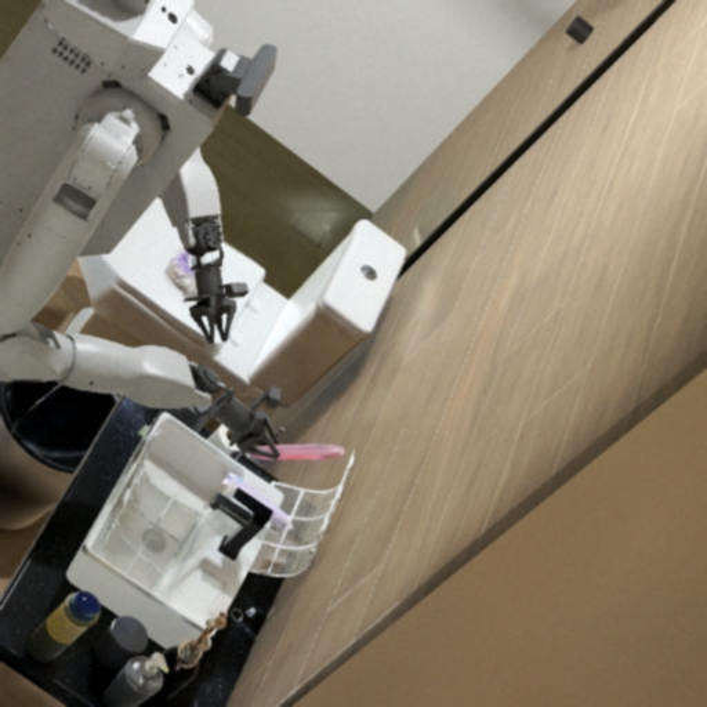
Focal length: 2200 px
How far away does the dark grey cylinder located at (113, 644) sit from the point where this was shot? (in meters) 4.25
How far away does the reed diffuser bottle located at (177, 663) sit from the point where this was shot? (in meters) 4.26
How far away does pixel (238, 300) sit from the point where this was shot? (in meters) 5.58
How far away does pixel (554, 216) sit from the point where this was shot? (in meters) 4.69
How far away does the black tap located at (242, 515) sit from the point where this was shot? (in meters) 4.39
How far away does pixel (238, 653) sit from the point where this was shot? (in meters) 4.52
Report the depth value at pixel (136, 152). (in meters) 3.99
